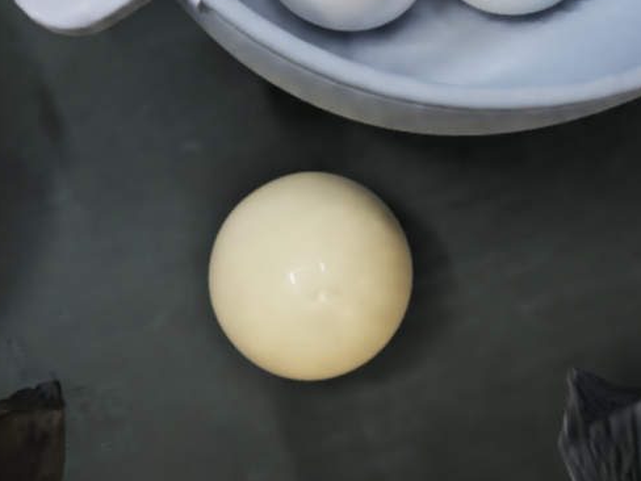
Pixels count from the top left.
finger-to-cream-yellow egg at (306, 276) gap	2.0 centimetres
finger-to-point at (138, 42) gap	9.1 centimetres
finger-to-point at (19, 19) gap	11.0 centimetres
